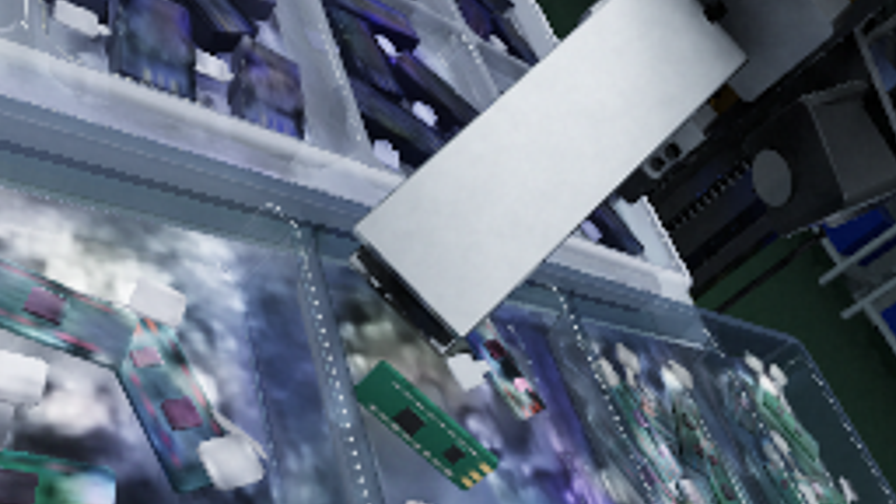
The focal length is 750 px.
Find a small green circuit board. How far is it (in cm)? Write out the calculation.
Pixel: (421, 435)
Endpoints: (364, 374), (482, 476)
Apparent size = √((482 − 364)² + (476 − 374)²) = 156 px
True size ≈ 2.8 cm
Depth = focal length × true size ÷ apparent size = 750 × 2.8 ÷ 156 = 13.5 cm
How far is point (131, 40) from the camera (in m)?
0.153
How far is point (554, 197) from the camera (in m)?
0.127
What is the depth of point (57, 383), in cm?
10.1
